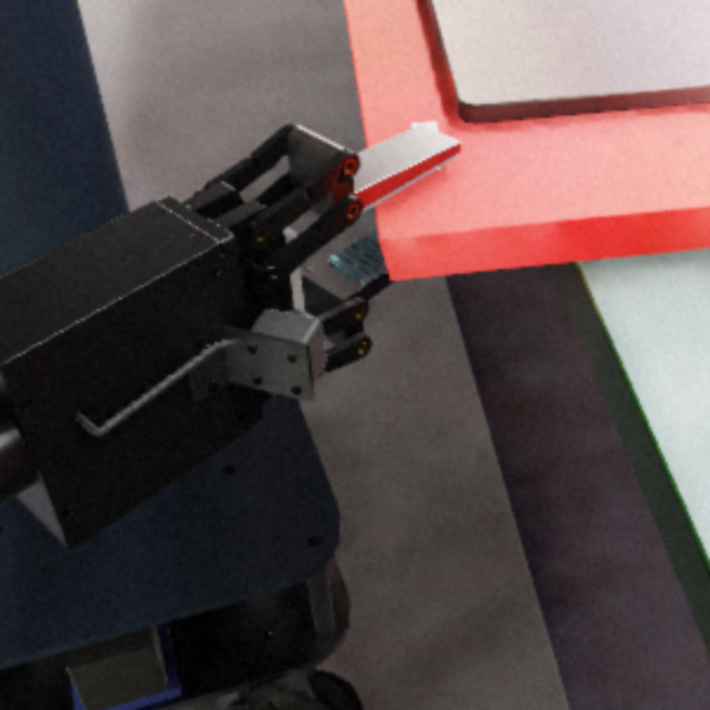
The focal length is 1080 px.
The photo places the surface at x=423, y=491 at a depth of 1347 millimeters.
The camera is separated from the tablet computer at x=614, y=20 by 542 millimeters.
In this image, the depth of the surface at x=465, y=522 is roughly 1306 millimeters.
